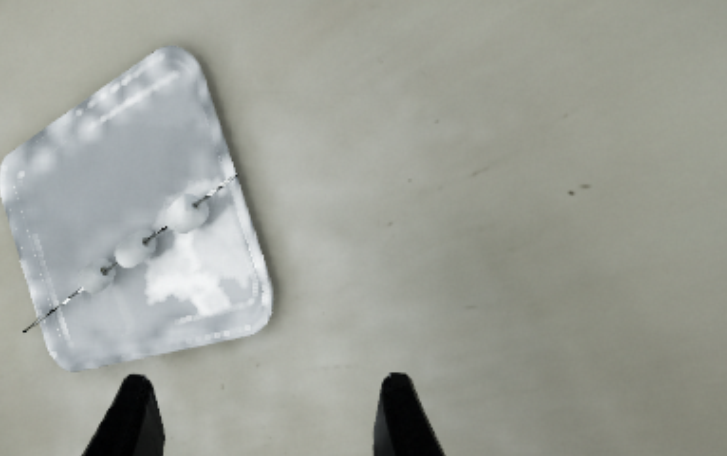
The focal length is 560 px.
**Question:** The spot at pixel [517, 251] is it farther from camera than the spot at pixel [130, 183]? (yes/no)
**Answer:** no

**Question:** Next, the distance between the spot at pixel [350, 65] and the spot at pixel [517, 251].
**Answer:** around 0.130 m

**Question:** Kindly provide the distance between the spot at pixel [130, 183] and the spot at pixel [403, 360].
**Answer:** around 0.230 m

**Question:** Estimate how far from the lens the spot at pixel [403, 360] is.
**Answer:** around 0.320 m

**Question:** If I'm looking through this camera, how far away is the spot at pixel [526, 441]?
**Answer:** around 0.297 m

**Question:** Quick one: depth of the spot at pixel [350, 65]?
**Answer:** around 0.303 m

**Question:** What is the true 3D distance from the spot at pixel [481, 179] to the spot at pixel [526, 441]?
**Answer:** around 0.134 m

